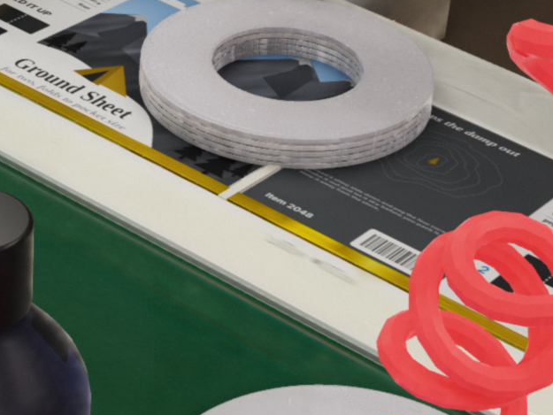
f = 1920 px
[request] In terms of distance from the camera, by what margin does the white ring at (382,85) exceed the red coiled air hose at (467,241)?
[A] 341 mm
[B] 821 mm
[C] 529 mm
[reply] [B] 821 mm
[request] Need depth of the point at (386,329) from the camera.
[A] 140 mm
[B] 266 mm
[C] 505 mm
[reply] [C] 505 mm
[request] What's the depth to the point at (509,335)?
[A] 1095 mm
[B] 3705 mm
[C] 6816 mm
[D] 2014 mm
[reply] [A] 1095 mm
